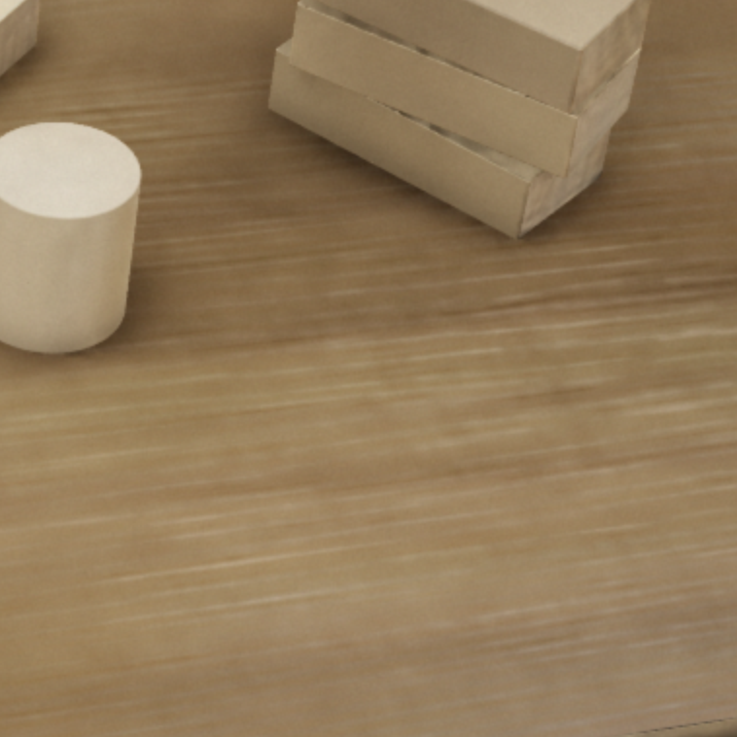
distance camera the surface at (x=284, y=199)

75.7 centimeters

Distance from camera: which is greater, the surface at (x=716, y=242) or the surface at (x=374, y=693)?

The surface at (x=716, y=242)

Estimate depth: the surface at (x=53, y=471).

68.7 centimeters

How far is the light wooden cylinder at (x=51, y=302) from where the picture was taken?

70.4 centimeters

